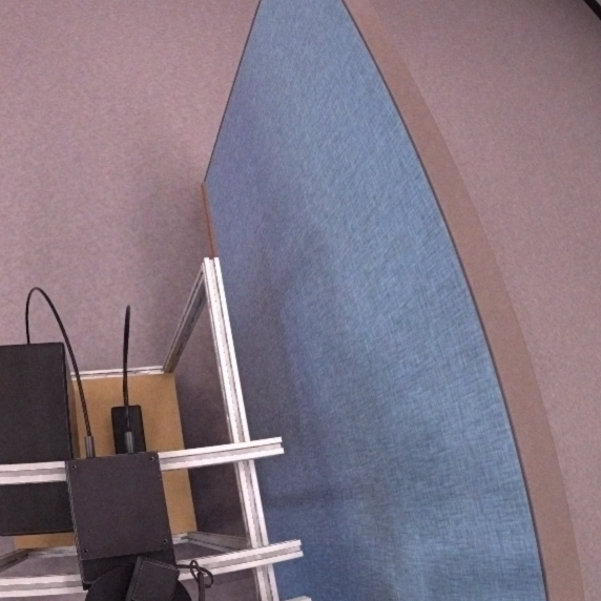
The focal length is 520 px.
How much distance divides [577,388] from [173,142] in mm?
1593

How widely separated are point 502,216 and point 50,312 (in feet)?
5.246

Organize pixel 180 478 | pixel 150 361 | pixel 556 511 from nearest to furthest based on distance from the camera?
pixel 556 511 < pixel 180 478 < pixel 150 361

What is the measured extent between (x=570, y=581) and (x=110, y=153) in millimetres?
1474

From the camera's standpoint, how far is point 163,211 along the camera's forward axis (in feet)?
4.533

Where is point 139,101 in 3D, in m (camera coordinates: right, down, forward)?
(-0.511, -0.648, 1.526)

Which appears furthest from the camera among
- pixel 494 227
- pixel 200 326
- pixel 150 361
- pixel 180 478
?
pixel 494 227

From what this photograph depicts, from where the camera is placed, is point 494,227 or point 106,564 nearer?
point 106,564

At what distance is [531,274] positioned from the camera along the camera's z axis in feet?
5.873

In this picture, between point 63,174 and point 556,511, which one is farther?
point 63,174

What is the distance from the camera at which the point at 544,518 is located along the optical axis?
389mm

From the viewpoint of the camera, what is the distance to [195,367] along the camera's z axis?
122.9cm

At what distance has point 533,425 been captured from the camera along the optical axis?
0.424 metres

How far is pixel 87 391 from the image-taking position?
965mm

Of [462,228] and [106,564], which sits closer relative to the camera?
[106,564]

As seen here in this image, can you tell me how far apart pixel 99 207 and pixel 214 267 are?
0.822m

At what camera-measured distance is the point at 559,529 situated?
390 mm

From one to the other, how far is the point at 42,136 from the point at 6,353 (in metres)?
0.961

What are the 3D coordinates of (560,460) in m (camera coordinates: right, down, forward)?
(0.859, 0.516, 1.492)

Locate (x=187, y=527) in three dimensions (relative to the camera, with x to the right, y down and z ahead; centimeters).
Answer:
(-21.3, 44.8, 92.8)

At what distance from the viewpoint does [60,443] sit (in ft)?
2.113

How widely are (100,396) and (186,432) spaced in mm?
256

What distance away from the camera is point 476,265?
1.570 ft
